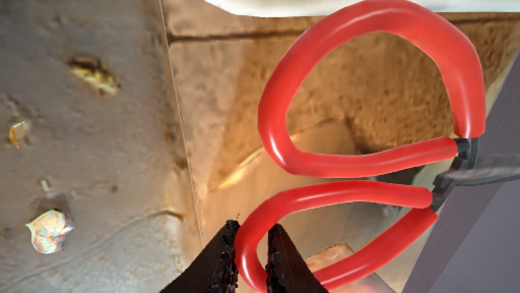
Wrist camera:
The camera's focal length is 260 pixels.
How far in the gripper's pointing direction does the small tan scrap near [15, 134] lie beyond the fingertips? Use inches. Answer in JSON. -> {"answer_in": 6.7}
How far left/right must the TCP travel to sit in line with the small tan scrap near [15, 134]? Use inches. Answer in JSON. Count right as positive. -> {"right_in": -10.1}
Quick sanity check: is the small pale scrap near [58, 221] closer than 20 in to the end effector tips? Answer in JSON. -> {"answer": true}
